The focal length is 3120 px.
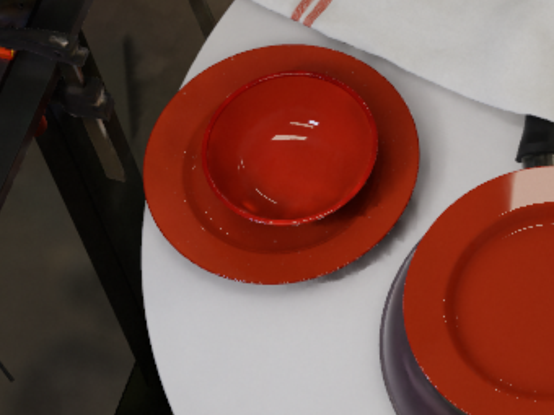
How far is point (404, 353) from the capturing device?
274.0 centimetres

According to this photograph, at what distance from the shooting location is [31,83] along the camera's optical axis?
9.181ft

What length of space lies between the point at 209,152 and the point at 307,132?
102 millimetres

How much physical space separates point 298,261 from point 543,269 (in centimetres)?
23.7

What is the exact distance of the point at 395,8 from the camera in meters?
2.970

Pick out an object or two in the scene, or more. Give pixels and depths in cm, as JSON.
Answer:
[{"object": "red bowl", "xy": [294, 147], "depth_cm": 291.1}]

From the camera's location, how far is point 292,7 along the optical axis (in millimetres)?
2987

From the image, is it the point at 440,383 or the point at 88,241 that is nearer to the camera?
the point at 440,383

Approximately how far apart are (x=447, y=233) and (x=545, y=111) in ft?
0.601

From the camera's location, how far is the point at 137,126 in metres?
3.824

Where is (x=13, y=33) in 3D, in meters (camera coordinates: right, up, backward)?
(-0.234, 0.155, -2.781)

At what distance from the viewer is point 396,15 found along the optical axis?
296.6cm

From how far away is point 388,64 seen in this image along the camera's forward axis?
295.0cm

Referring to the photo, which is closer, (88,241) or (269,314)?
(269,314)

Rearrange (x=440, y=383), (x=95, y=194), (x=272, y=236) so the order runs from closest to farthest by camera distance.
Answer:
(x=440, y=383), (x=272, y=236), (x=95, y=194)

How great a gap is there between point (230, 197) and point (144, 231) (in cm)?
9.6

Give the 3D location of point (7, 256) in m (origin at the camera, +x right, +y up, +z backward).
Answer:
(-0.324, -0.059, -3.761)

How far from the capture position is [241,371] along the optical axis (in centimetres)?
281.6
